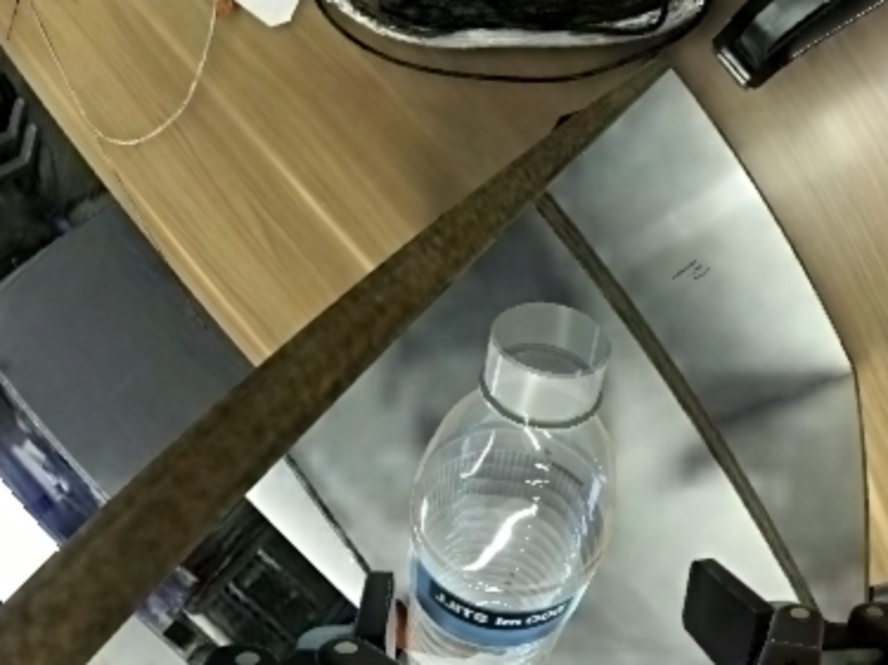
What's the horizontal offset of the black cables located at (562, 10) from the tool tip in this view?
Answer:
right by 67 millimeters
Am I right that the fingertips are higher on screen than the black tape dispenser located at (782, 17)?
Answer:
no
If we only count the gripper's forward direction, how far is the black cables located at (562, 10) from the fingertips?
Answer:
228 millimeters
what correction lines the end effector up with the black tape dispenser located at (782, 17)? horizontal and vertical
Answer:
right by 188 millimeters, up by 267 millimeters
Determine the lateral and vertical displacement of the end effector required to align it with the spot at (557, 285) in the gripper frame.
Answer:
right by 5 millimeters, up by 85 millimeters
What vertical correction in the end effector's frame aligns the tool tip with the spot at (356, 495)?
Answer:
down by 15 millimeters
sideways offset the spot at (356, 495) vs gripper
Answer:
left by 68 millimeters
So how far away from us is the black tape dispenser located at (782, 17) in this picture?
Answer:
267 millimeters
